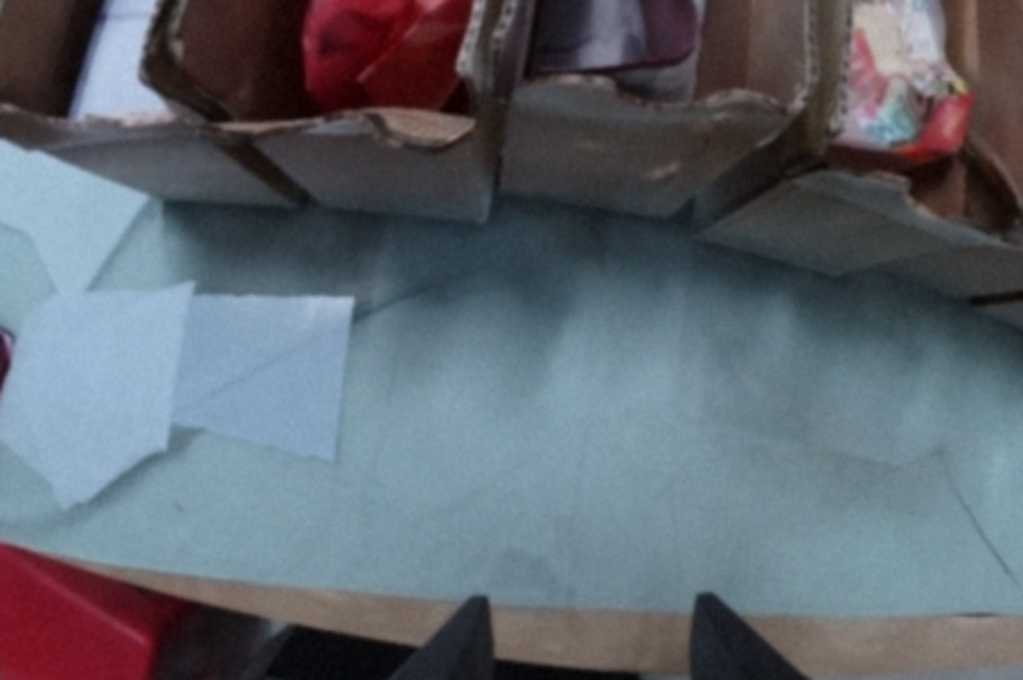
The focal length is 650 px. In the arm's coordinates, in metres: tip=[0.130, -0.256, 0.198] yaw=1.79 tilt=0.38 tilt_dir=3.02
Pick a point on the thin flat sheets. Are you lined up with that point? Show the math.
Thin flat sheets: at (118, 395)
Going straight down, the gripper lands at: (518, 426)
Offset right in the image ≈ -0.250 m
Offset up in the image ≈ 0.029 m
Image right, in the arm's axes = (cos(yaw), sin(yaw)) = (cos(1.79), sin(1.79)) = (-0.217, 0.976)
Image up, in the arm's axes = (-sin(yaw), cos(yaw)) = (-0.976, -0.217)
Move = offset right × image right + offset up × image up = -0.250 × (-0.217, 0.976) + 0.029 × (-0.976, -0.217) = (0.026, -0.250) m
New position = tip + move = (0.130, -0.256) + (0.026, -0.250) = (0.156, -0.506) m
Distance to move = √(0.026² + (-0.250)²) = 0.251 m
Lined up (within 0.02 m)? 0.251 ≥ 0.02, so no
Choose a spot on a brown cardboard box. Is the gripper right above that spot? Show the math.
Brown cardboard box: at (593, 131)
Going straight down, the gripper lands at: (518, 426)
Offset right in the image ≈ 0.028 m
Offset up in the image ≈ 0.139 m
Image right, in the arm's axes = (cos(yaw), sin(yaw)) = (cos(1.79), sin(1.79)) = (-0.217, 0.976)
Image up, in the arm's axes = (-sin(yaw), cos(yaw)) = (-0.976, -0.217)
Move = offset right × image right + offset up × image up = 0.028 × (-0.217, 0.976) + 0.139 × (-0.976, -0.217) = (-0.142, -0.003) m
New position = tip + move = (0.130, -0.256) + (-0.142, -0.003) = (-0.012, -0.259) m
Distance to move = √((-0.142)² + (-0.003)²) = 0.142 m
Lined up (within 0.02 m)? 0.142 ≥ 0.02, so no
